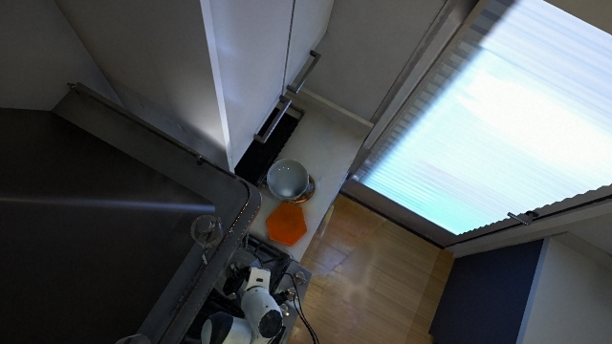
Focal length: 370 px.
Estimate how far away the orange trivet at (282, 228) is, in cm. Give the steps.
Real size ≈ 18.2 cm
Edges: (271, 239), (302, 209)
Apparent size = √((302 - 271)² + (239 - 209)²) = 43 px
Depth = focal length × real size / apparent size = 370 × 18.2 / 43 = 156.6 cm
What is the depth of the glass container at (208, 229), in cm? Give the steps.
Real size ≈ 5.9 cm
Edges: (196, 240), (220, 219)
Apparent size = √((220 - 196)² + (240 - 219)²) = 32 px
Depth = focal length × real size / apparent size = 370 × 5.9 / 32 = 68.2 cm
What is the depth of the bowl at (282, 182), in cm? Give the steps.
Real size ≈ 17.6 cm
Edges: (287, 158), (287, 199)
Apparent size = 199 - 158 = 41 px
Depth = focal length × real size / apparent size = 370 × 17.6 / 41 = 158.8 cm
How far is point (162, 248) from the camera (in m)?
0.654
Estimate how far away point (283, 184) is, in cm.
158.4
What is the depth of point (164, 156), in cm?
76.6
